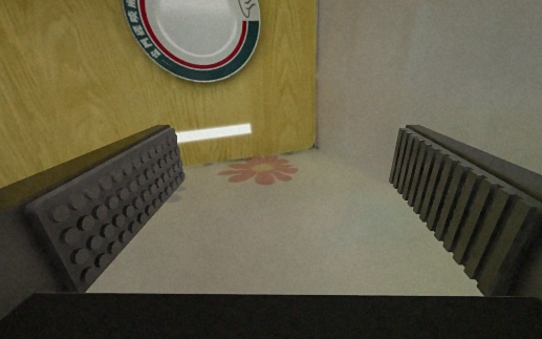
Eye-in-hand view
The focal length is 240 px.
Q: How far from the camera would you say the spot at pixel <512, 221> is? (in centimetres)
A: 4.0 cm
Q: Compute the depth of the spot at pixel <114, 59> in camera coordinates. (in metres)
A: 0.398 m
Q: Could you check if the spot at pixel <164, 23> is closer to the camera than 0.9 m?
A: Yes
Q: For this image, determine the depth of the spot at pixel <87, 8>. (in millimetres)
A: 371 mm
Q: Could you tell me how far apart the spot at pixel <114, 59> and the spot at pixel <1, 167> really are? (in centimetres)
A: 25.4 cm
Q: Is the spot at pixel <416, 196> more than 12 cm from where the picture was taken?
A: No
